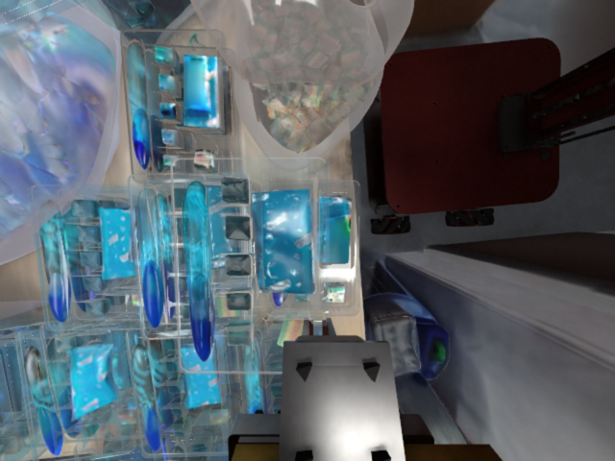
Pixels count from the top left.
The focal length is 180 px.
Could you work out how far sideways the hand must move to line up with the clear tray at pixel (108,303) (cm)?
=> left by 22.2 centimeters
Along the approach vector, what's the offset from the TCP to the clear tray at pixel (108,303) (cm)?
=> 6.0 centimeters
